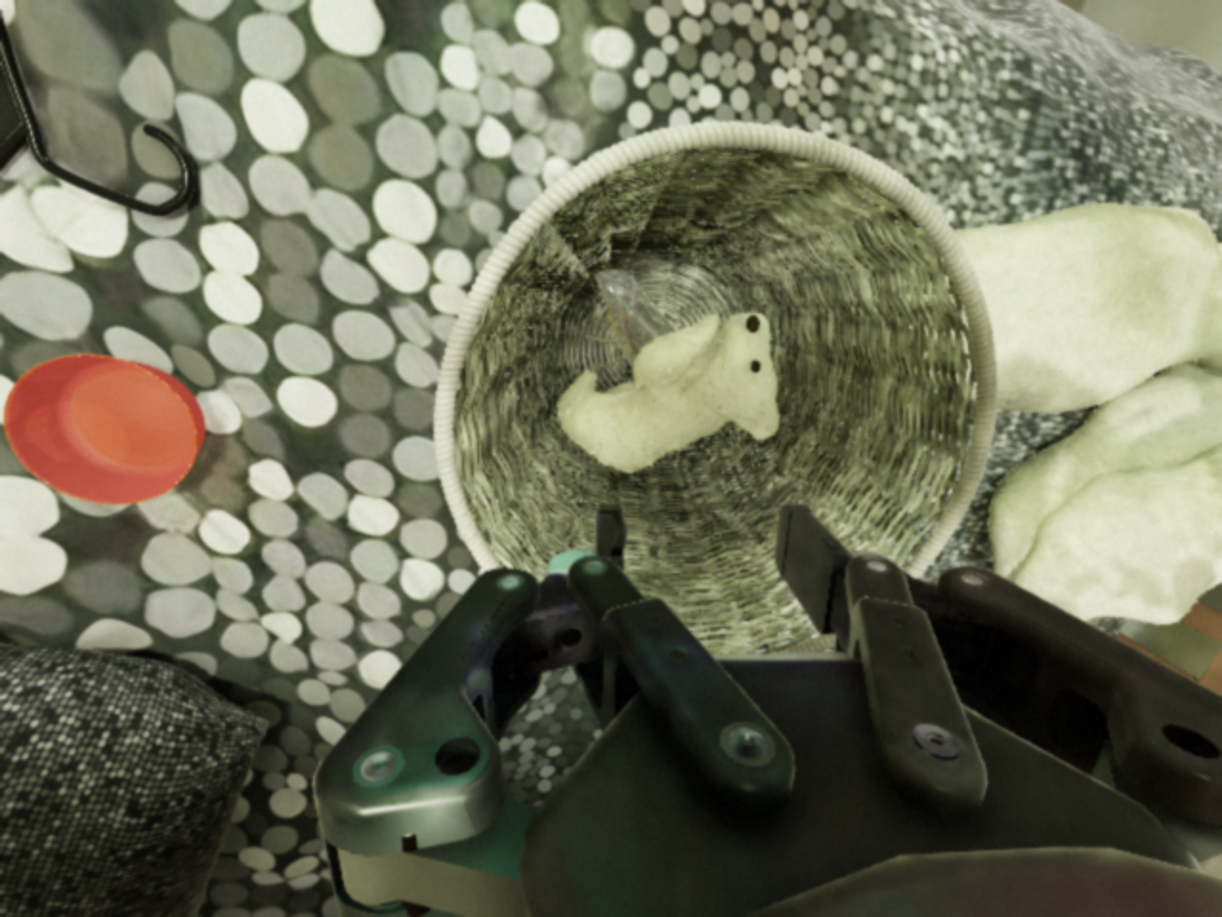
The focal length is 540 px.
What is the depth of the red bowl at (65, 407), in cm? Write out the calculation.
Actual size ~ 11.7 cm
Opposite edges: (84, 500), (119, 359)
Size in the image = sqrt((119 - 84)**2 + (500 - 359)**2) = 145 px
Depth = focal length * actual size / size in the image = 540 * 11.7 / 145 = 43.6 cm
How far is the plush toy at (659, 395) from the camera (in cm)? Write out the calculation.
Actual size ~ 16.6 cm
Opposite edges: (561, 420), (772, 368)
Size in the image = sqrt((772 - 561)**2 + (420 - 368)**2) = 217 px
Depth = focal length * actual size / size in the image = 540 * 16.6 / 217 = 41.3 cm
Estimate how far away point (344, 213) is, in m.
0.40
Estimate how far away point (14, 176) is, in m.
0.37
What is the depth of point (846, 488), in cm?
35.6
